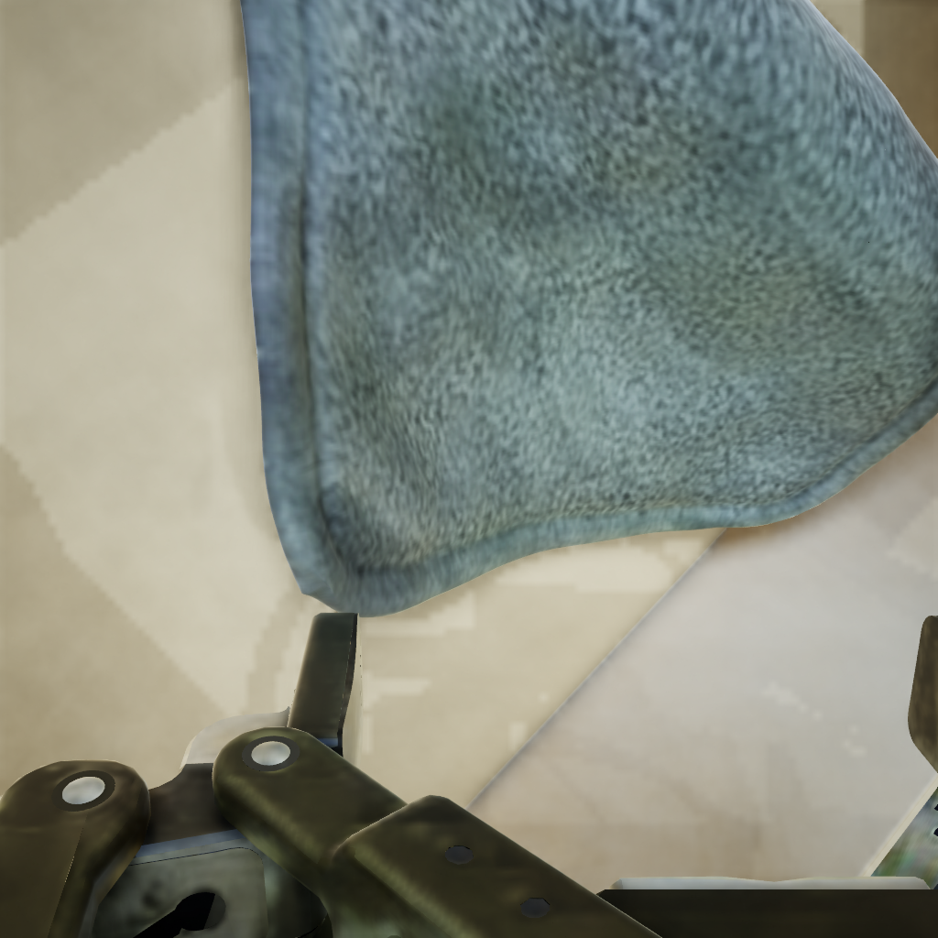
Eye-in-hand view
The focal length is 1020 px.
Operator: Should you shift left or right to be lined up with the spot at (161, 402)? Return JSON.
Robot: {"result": "left"}
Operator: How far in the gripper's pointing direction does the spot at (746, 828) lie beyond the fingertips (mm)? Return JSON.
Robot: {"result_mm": 89}
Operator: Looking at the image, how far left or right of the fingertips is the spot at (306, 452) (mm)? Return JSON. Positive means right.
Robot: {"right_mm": -55}
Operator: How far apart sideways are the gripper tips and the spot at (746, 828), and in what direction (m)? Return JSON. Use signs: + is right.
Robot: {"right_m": 0.054}
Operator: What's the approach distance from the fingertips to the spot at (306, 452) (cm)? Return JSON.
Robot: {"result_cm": 2.0}
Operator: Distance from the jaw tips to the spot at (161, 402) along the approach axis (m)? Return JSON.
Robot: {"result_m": 0.025}
